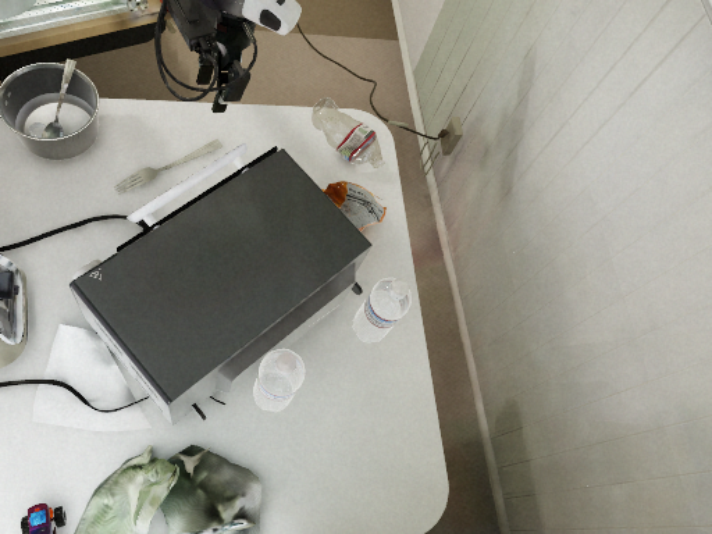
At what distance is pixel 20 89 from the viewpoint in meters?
1.03

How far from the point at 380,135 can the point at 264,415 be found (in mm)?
591

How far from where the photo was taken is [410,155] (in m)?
2.14

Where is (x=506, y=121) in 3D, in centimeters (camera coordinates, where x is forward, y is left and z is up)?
(161.7, -40.0, 38.5)

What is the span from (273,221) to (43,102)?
538mm

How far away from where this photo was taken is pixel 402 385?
1025 millimetres

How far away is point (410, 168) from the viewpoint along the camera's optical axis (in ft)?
6.95

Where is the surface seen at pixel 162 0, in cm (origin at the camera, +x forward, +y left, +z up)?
(81.7, 26.0, 35.7)

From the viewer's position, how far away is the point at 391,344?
3.445ft

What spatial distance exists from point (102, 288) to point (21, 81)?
1.576ft

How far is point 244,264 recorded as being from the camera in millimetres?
829

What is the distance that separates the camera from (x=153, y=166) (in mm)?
1085

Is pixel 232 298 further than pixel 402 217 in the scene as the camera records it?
No

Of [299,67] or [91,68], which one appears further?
[299,67]

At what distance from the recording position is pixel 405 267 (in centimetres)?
111.4

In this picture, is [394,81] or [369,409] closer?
[369,409]

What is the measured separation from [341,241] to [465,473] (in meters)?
1.12
